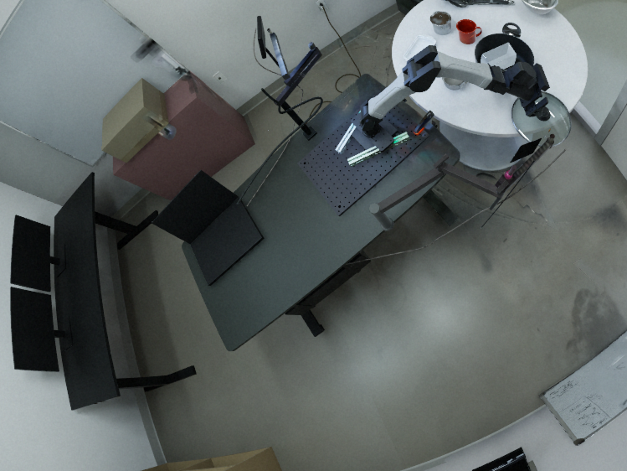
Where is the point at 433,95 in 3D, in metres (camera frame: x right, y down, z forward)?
(0.490, -0.553, 1.192)

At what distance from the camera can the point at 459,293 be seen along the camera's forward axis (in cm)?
165.7

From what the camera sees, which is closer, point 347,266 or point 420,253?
point 347,266

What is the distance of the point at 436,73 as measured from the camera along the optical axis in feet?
2.603

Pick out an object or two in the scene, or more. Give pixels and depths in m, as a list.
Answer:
- laptop [216,253]: 1.414 m
- steel bowl [533,0]: 1.046 m
- whiteboard [593,393]: 0.987 m

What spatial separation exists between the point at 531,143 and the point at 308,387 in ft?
5.779

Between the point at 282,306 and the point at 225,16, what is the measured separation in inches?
71.85

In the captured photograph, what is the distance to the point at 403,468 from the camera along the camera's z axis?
1.528 metres

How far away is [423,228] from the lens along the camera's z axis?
5.971 ft

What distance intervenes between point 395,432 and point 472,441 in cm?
43.6

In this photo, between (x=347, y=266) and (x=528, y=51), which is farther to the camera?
(x=347, y=266)

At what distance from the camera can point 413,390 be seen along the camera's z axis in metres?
1.633

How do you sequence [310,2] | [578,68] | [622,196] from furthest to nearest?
[310,2], [622,196], [578,68]

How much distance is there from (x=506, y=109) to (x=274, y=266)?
1.094m

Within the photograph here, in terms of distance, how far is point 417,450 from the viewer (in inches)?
60.16

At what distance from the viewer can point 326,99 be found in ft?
7.557

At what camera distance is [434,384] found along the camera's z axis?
159.6 centimetres

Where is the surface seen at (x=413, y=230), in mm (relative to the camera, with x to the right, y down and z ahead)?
(575, -25, 1841)
